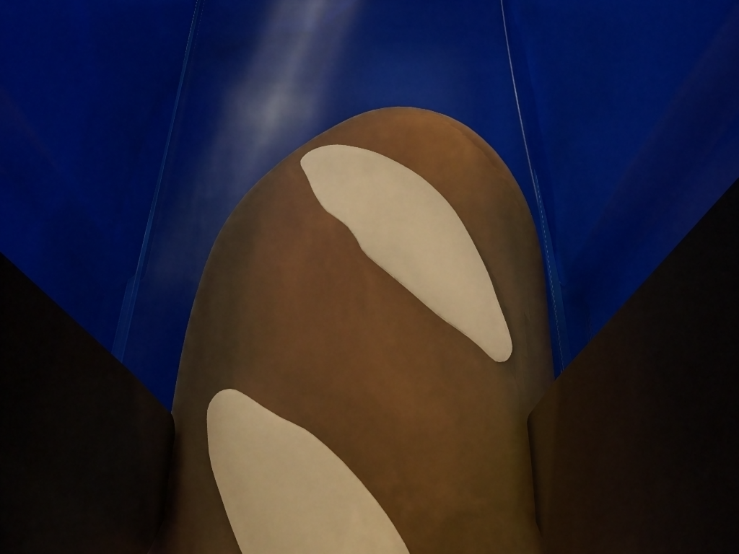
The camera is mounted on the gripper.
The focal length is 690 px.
For this image, determine the depth of point (207,344). In inches, please. Just the number. -> 4.1
Report the depth value at point (26,223). In inches, please. Just the number. -> 4.9
Looking at this photo, is point (531,45) farther from the camera than point (337,261)? Reply YES or NO. -> YES
Which lies at a shorter distance from the camera: point (348,343) or point (374,141)? -> point (348,343)
